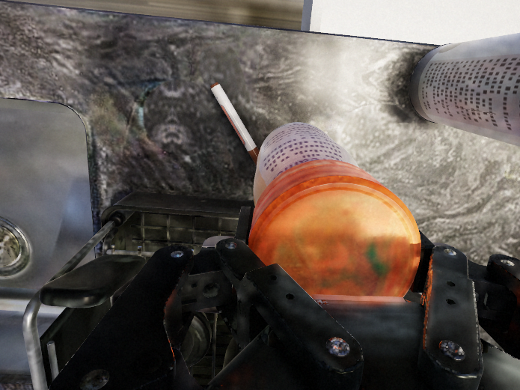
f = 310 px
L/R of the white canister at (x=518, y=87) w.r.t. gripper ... right
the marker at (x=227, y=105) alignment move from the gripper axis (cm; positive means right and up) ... -6.7, 5.1
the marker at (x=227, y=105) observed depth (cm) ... 30.5
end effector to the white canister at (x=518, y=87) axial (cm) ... 2.5
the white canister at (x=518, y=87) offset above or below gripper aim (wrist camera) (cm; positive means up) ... 7.0
